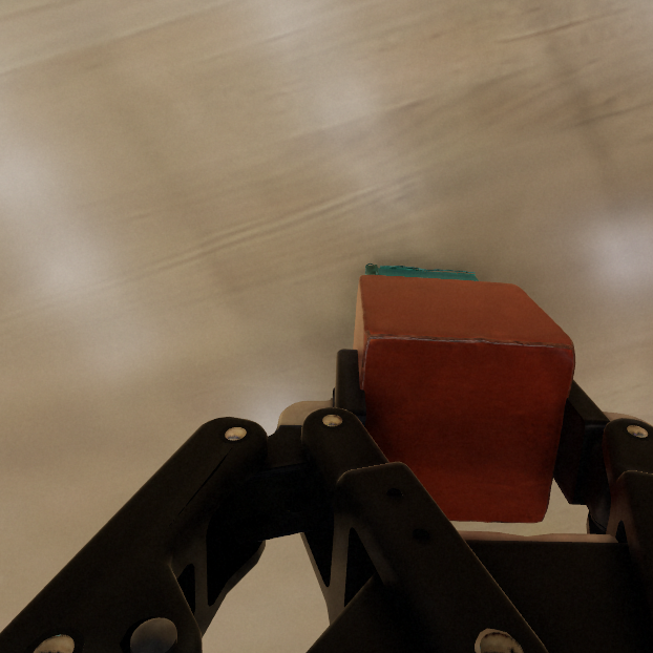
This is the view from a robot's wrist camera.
Q: camera to the spot at pixel (411,4) distance pls
A: about 19.4 cm
Q: what's the real distance the spot at pixel (55,259) to the spot at pixel (123,35)
A: about 9.2 cm
Q: Give me the range from the camera to the spot at pixel (205,424).
A: about 11.4 cm
Q: what is distance of the spot at pixel (208,453) to the camera
A: about 10.6 cm
